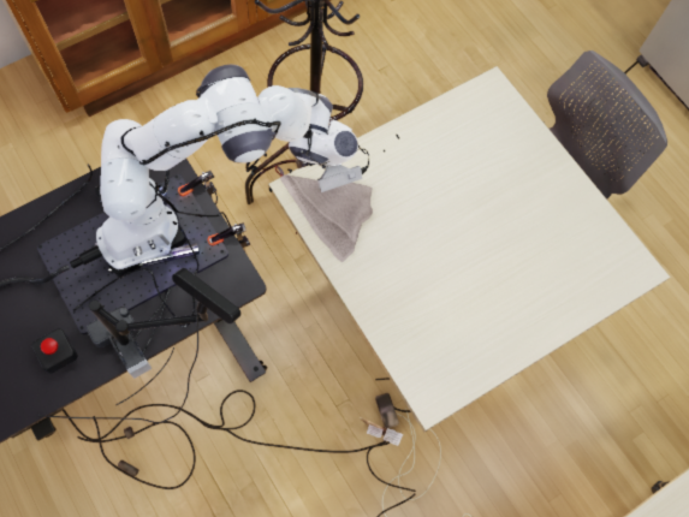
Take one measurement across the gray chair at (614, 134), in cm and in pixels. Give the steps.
True span ≈ 43.2 cm
Edges: (564, 73), (645, 171)
Apparent span = sqrt((645 - 564)^2 + (171 - 73)^2) = 127 px
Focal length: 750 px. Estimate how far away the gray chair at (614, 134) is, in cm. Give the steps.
Depth = focal length * true span / apparent span = 750 * 43.2 / 127 = 255.1 cm
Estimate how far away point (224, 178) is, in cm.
317.4
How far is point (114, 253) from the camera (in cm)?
200.9
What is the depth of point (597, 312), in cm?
223.1
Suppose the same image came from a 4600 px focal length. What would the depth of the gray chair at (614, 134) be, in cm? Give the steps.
Depth = focal length * true span / apparent span = 4600 * 43.2 / 127 = 1564.7 cm
